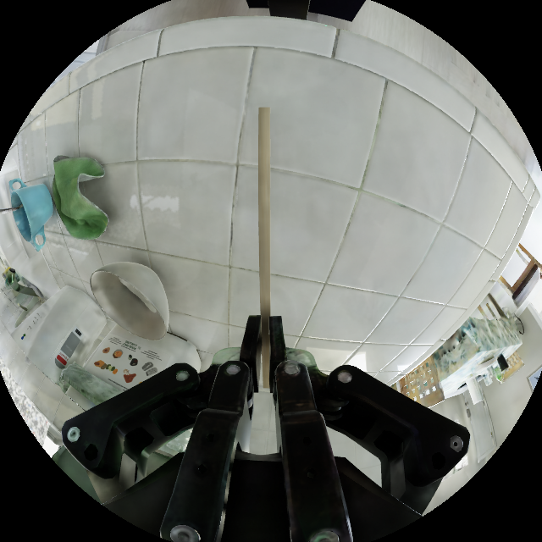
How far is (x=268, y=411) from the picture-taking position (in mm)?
394

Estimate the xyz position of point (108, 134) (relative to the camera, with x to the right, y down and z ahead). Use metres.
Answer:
(-0.177, -0.149, 0.128)

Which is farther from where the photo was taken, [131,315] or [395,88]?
[131,315]

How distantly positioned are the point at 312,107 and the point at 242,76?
0.06m

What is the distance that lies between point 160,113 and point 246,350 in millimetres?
206

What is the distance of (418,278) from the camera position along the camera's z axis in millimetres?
206

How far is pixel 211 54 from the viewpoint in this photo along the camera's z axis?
89 mm

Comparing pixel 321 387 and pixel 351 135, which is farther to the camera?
pixel 351 135

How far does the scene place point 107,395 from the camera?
182 millimetres

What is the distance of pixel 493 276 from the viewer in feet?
0.61

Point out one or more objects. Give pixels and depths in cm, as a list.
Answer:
- thin wooden stick [266,185]: 8.4 cm
- green cloth [73,212]: 14.5 cm

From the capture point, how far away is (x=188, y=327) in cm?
30.9

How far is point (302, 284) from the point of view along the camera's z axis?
8.98 inches

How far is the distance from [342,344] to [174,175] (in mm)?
329

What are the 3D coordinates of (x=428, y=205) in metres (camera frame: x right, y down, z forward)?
(0.162, -0.067, 0.151)

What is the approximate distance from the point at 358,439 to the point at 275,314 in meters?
0.21

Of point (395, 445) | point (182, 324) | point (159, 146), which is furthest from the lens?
point (182, 324)

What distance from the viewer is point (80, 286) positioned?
29.5 cm
